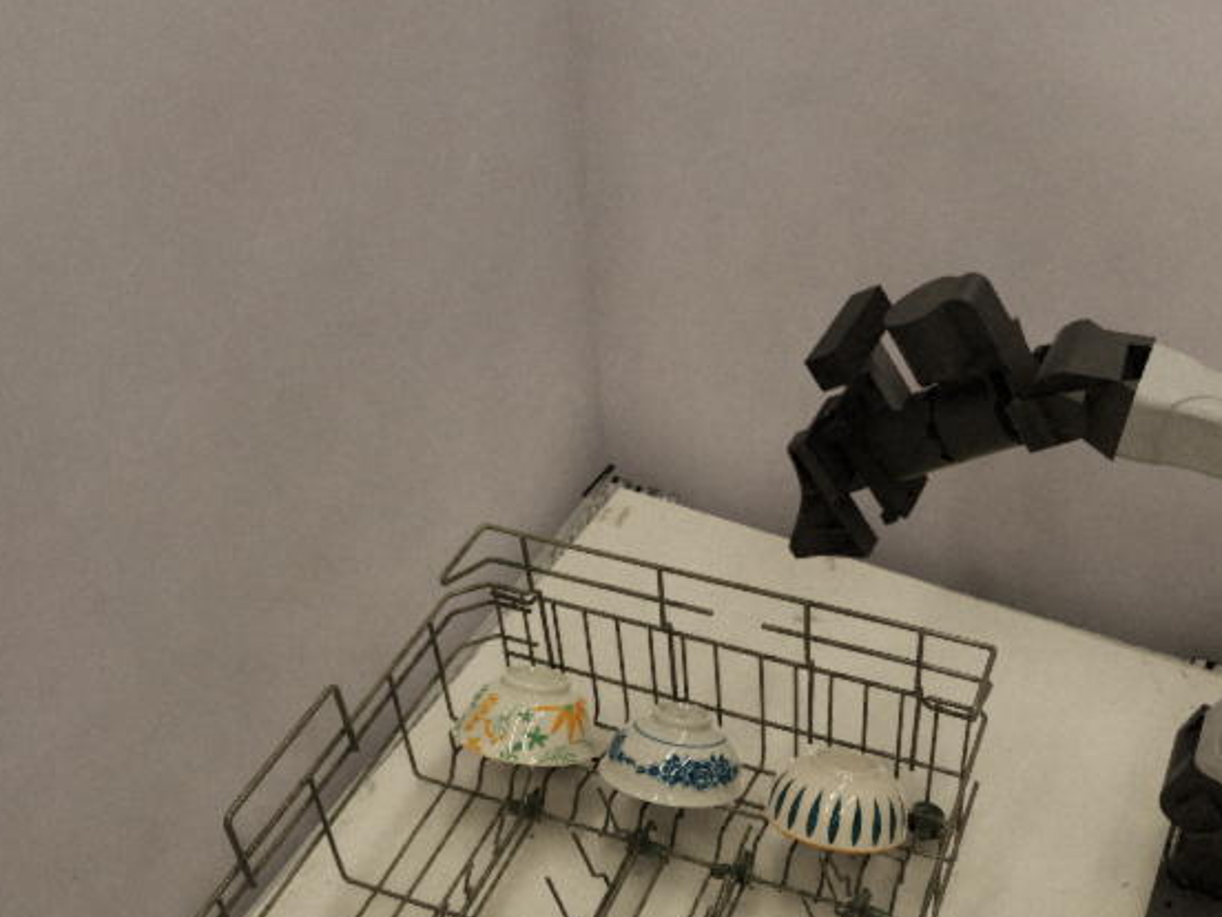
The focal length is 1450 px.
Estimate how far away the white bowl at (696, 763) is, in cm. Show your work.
Actual size ≈ 10.9 cm
Edge pixels: (604, 755), (741, 755)
Apparent size = 741 - 604 = 137 px
Distance from the camera = focal length · actual size / apparent size = 1450 · 10.9 / 137 = 115.4 cm
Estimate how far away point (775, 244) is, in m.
1.349
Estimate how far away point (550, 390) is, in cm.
143.9
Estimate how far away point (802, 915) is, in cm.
116.7
